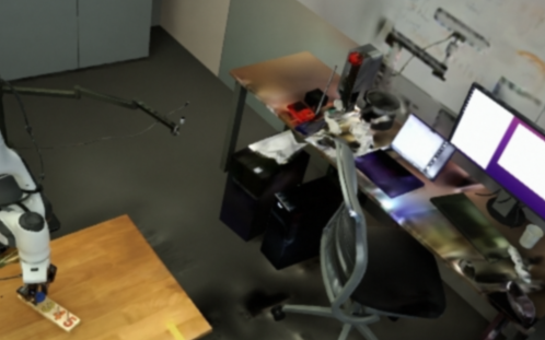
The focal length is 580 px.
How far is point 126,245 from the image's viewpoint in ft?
7.016

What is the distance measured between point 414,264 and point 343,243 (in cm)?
43.0

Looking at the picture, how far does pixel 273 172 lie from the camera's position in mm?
3064

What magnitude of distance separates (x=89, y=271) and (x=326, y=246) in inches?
44.23

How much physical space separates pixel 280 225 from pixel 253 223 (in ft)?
0.778

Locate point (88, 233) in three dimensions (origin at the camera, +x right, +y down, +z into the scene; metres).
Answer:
(-0.674, 0.233, 2.145)

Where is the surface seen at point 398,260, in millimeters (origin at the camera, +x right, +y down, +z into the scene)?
(594, 427, 2717)

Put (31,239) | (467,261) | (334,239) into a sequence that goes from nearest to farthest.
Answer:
(31,239) → (467,261) → (334,239)

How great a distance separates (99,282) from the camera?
199.4 cm

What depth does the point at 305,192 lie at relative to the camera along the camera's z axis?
306.1 centimetres

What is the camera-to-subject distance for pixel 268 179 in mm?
3060

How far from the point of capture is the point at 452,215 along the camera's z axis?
269.3cm

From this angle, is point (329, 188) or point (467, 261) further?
point (329, 188)

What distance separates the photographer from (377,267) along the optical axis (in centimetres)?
265.7

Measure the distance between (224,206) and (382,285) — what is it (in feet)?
3.657

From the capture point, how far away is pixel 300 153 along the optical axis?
3.231 metres

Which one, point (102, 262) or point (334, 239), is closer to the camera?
point (102, 262)
